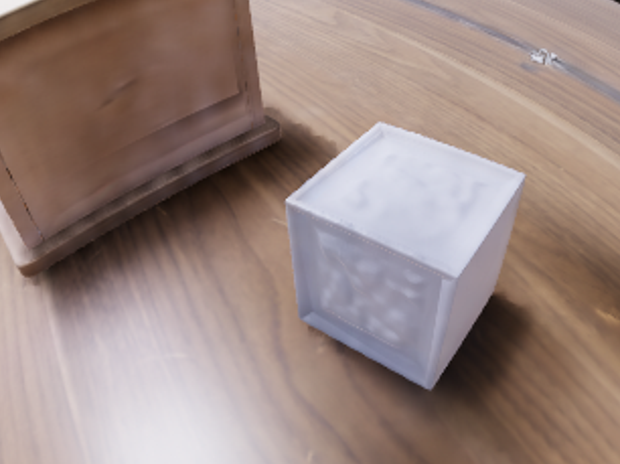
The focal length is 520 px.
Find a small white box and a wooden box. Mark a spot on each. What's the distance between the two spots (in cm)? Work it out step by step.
Small white box: pixel (388, 256), depth ≈ 13.5 cm
Wooden box: pixel (126, 122), depth ≈ 20.6 cm
Offset across the image ≈ 11.8 cm
Depth offset = 20.6 - 13.5 = 7.1 cm
Distance = √(offset across the image² + depth offset²) = √(11.8² + 7.1²) = 13.8 cm
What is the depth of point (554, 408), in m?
0.152
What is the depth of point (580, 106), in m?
0.275
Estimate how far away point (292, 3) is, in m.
0.424
